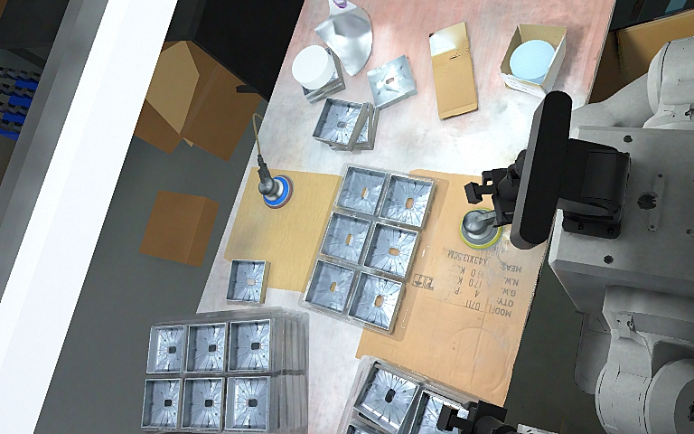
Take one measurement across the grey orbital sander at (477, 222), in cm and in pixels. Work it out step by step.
Real span ≈ 11.8 cm
Opposite edges: (470, 209), (490, 248)
Span in pixels = √((490 − 470)² + (248 − 209)²) = 44 px
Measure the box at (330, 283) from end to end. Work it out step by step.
Real span ≈ 13.4 cm
Opposite edges: (323, 308), (337, 264)
Span in pixels = √((337 − 323)² + (308 − 264)²) = 46 px
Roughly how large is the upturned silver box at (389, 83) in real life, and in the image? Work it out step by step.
Real span ≈ 13.6 cm
Opposite edges: (371, 91), (412, 73)
Span in pixels = √((412 − 371)² + (91 − 73)²) = 45 px
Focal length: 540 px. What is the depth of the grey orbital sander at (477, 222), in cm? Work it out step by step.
Depth = focal length × real span / span in pixels = 540 × 11.8 / 44 = 144.8 cm
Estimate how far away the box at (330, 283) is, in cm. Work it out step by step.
Depth = focal length × real span / span in pixels = 540 × 13.4 / 46 = 157.3 cm
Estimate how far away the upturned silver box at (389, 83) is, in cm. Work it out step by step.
Depth = focal length × real span / span in pixels = 540 × 13.6 / 45 = 163.2 cm
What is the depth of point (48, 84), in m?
0.547
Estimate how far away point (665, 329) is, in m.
0.615
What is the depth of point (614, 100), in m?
1.048
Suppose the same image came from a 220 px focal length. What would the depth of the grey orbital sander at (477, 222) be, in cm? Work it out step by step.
Depth = focal length × real span / span in pixels = 220 × 11.8 / 44 = 59.0 cm
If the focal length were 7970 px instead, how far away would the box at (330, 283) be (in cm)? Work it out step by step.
Depth = focal length × real span / span in pixels = 7970 × 13.4 / 46 = 2321.7 cm
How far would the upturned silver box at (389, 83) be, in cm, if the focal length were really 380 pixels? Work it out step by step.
Depth = focal length × real span / span in pixels = 380 × 13.6 / 45 = 114.8 cm
